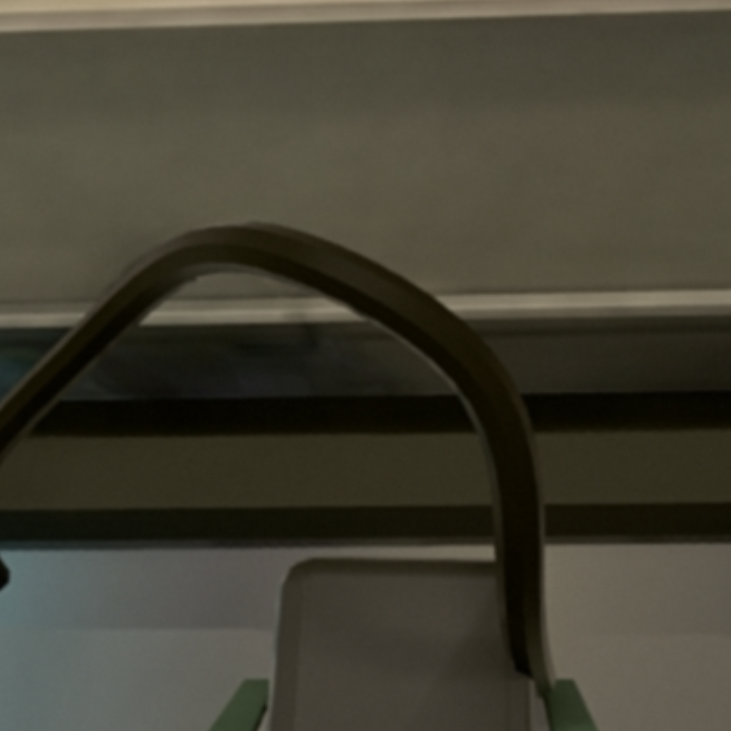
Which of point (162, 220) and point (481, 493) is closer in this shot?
point (162, 220)

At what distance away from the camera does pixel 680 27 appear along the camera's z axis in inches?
9.10

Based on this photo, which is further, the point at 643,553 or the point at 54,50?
the point at 643,553

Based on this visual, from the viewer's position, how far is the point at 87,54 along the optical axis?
24.9cm

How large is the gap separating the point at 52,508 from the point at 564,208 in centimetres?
19.2

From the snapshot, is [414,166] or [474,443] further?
[474,443]

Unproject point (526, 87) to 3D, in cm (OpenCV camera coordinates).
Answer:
(3.6, -6.2, 24.5)

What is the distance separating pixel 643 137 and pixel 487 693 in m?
0.172

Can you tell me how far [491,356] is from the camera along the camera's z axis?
0.302ft

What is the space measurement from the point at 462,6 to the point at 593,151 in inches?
2.18

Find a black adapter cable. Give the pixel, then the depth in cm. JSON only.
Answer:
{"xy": [453, 360], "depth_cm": 9.1}

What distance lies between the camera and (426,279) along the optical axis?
29.2 centimetres

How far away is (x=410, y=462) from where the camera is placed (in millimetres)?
345

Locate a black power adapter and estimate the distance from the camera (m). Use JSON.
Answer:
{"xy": [439, 693], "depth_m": 0.115}

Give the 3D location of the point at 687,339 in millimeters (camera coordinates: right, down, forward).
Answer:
(96, -8, 316)

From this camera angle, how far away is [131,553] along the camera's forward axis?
0.377m

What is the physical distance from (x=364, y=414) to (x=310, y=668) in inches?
9.38

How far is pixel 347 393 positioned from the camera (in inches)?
14.08

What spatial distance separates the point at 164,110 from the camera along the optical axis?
0.258m
